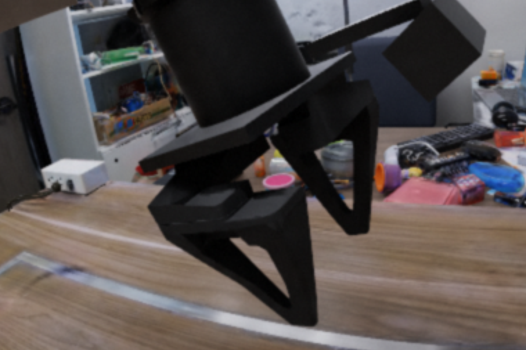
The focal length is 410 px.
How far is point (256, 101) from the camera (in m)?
0.16
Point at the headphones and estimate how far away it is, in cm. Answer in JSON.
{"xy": [508, 111], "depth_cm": 112.5}
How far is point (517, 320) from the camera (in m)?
0.29
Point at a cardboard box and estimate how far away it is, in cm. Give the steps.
Pixel: (126, 122)
Endpoints: (125, 98), (141, 132)
Span in the image = √((141 - 125)² + (132 - 98)²) = 38 px
True span ≈ 19.6 cm
Depth = focal length × true span / span in the image = 410 × 19.6 / 38 = 211.5 cm
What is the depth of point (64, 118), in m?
1.93
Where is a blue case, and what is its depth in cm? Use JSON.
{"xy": [508, 183], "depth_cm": 75.7}
